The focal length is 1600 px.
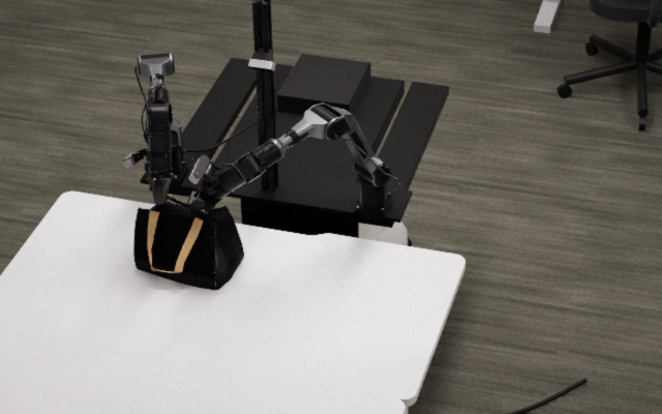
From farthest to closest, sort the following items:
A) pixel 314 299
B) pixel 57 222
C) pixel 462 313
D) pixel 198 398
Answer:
1. pixel 462 313
2. pixel 57 222
3. pixel 314 299
4. pixel 198 398

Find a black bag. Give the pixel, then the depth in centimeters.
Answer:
(161,241), 423.0 centimeters

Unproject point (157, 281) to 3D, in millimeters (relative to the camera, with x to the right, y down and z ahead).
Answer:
(-461, 197, 4273)

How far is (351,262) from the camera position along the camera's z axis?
4325 millimetres

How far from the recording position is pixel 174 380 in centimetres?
395.0

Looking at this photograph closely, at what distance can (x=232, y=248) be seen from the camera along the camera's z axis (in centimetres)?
427.9

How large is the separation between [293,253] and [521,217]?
158.8 centimetres

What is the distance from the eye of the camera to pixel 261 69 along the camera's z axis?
4.310m

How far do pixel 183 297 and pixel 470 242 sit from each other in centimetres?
166.5

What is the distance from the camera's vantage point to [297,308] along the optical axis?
4168mm

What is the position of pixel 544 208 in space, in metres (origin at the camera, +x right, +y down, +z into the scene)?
(0.770, 0.006, 5.785)

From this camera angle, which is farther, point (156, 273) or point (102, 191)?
point (102, 191)

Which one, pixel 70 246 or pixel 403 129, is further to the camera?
pixel 403 129

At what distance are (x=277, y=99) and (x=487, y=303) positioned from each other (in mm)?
1040

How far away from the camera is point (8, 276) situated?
4298 millimetres

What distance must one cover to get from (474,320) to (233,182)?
146.2 cm

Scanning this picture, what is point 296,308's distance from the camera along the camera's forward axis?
4168mm

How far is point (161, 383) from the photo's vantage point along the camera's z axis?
394.2 cm
